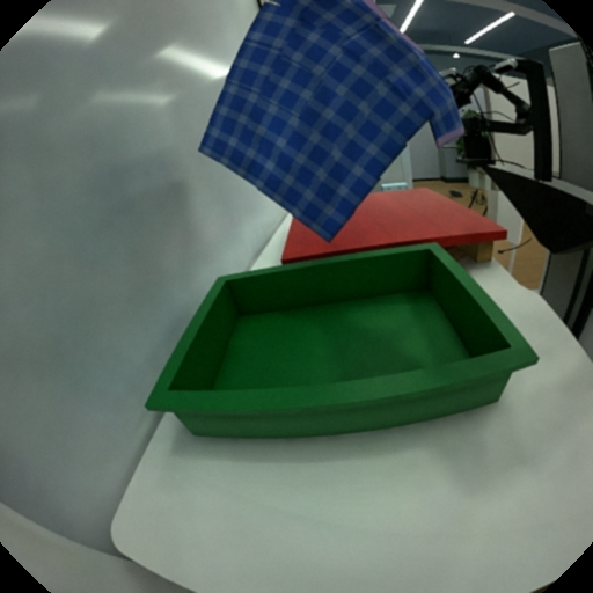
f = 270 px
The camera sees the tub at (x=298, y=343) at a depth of 37.7 centimetres.
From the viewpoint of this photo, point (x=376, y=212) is 60.2 centimetres away.
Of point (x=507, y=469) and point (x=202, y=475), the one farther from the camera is point (x=202, y=475).
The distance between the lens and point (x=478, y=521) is 12.6 centimetres.
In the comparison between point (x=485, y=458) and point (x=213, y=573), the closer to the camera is point (x=213, y=573).
